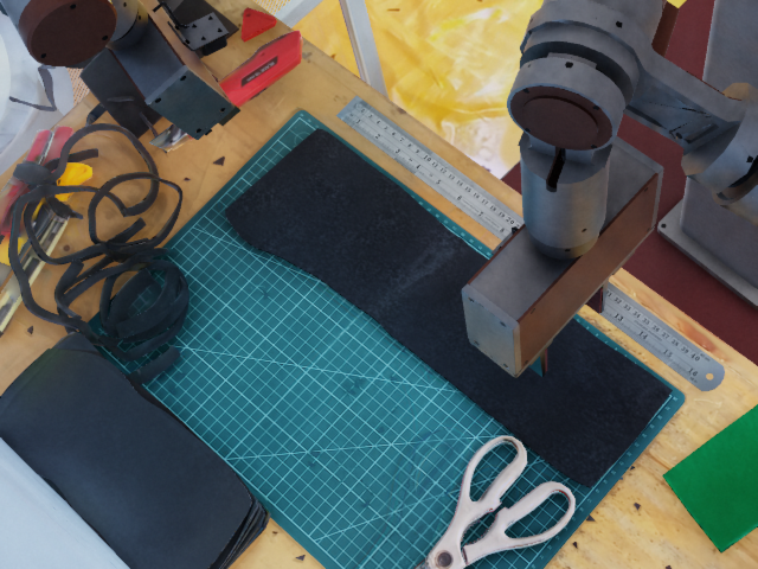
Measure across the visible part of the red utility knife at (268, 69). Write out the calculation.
True size ≈ 3.5 cm
Edge pixels: (255, 52), (277, 81)
Size in the image = √((277 - 255)² + (81 - 52)²) = 36 px
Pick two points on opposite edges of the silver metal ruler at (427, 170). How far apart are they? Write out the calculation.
True size ≈ 2.9 cm
Edge pixels: (421, 180), (439, 156)
Size in the image = √((439 - 421)² + (180 - 156)²) = 30 px
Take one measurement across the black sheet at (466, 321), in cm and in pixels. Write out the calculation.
True size ≈ 41.4 cm
Edge pixels: (267, 172), (631, 444)
Size in the image = √((631 - 267)² + (444 - 172)²) = 454 px
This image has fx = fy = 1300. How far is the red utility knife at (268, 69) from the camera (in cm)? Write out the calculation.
Depth = focal length · true size / size in the image = 1300 · 3.5 / 36 = 126.4 cm
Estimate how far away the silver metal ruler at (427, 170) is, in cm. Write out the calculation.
Depth = focal length · true size / size in the image = 1300 · 2.9 / 30 = 125.7 cm
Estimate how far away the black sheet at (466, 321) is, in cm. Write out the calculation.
Depth = focal length · true size / size in the image = 1300 · 41.4 / 454 = 118.5 cm
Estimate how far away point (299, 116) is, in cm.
123.5
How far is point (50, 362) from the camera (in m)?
1.12
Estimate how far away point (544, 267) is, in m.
0.83
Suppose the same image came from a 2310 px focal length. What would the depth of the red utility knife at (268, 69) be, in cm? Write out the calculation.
Depth = focal length · true size / size in the image = 2310 · 3.5 / 36 = 224.6 cm
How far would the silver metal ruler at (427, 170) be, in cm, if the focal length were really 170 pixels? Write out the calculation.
Depth = focal length · true size / size in the image = 170 · 2.9 / 30 = 16.4 cm
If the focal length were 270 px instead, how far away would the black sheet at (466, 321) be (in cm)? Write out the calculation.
Depth = focal length · true size / size in the image = 270 · 41.4 / 454 = 24.6 cm
